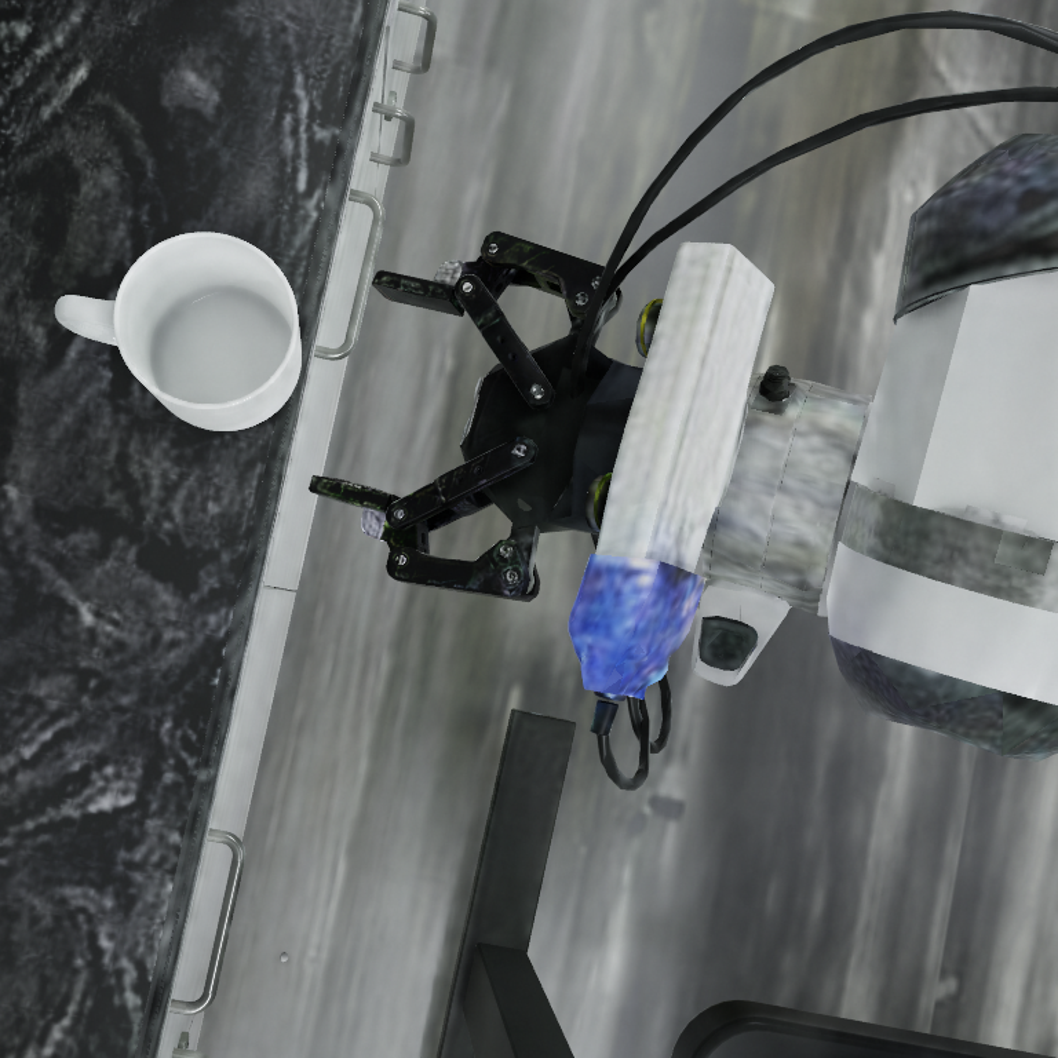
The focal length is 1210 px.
The white mug at pixel (189, 325) measures nine centimetres across.
In camera coordinates, the white mug at pixel (189, 325) has a depth of sixty centimetres.
